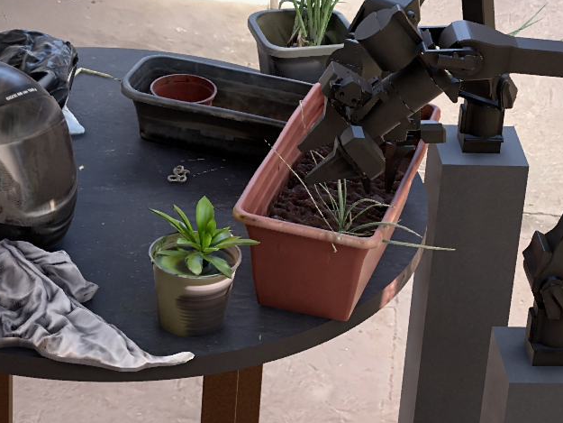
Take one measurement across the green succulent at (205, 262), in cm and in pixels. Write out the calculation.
Actual size ≈ 17.3 cm
Edges: (197, 203), (216, 331)
Size in pixels = √((216 − 197)² + (331 − 203)²) = 129 px
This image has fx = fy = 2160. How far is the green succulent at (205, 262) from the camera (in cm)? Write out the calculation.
Distance from the camera = focal length × actual size ÷ size in pixels = 2160 × 17.3 ÷ 129 = 289.7 cm
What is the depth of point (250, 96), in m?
3.391
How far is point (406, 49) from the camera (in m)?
2.661
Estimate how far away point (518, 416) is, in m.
2.893
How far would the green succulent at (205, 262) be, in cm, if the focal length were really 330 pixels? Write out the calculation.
Distance from the camera = focal length × actual size ÷ size in pixels = 330 × 17.3 ÷ 129 = 44.3 cm
